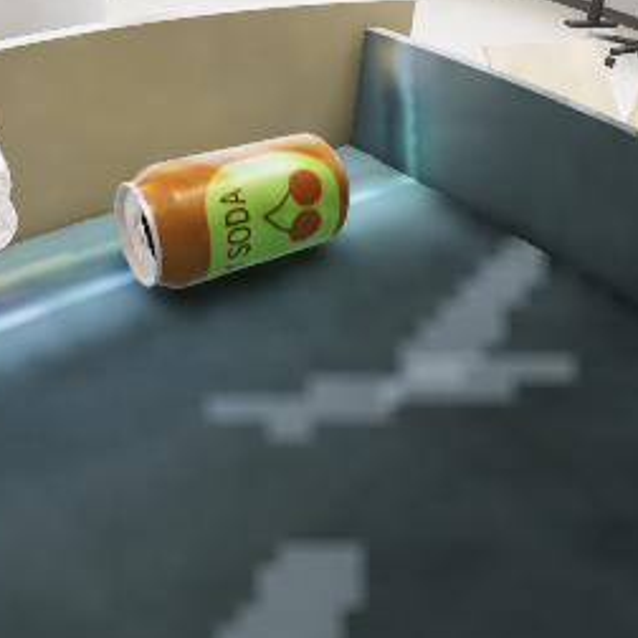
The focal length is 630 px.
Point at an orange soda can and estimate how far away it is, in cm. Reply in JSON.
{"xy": [221, 231], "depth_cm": 30.1}
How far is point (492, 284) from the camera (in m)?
0.365
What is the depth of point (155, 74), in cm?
36.0
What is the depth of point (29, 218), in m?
0.347
